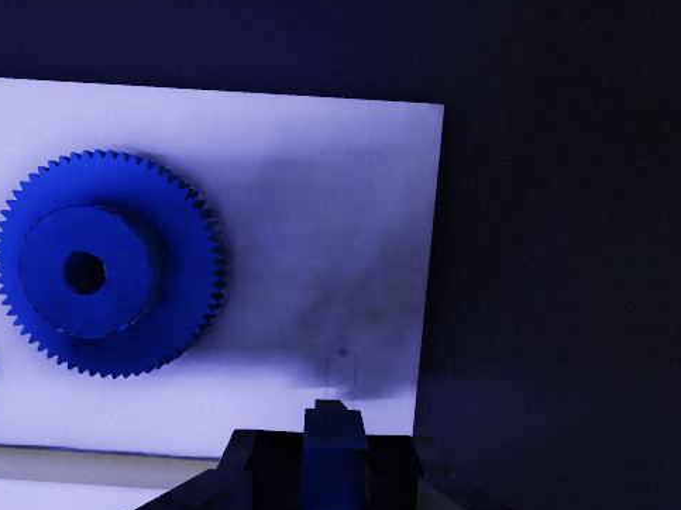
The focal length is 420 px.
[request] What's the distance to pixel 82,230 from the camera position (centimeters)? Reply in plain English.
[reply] Pixel 82,230 sits 10.0 cm from the camera.
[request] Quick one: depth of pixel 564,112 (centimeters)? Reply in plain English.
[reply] Pixel 564,112 is at a depth of 12.8 cm.
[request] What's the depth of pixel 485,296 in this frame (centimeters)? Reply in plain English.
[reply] The depth of pixel 485,296 is 13.1 cm.
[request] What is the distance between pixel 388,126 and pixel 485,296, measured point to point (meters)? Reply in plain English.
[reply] Between pixel 388,126 and pixel 485,296, the distance is 0.059 m.
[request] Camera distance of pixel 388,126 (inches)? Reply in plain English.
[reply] Pixel 388,126 has a depth from the camera of 4.7 in.
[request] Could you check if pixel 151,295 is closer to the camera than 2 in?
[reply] no
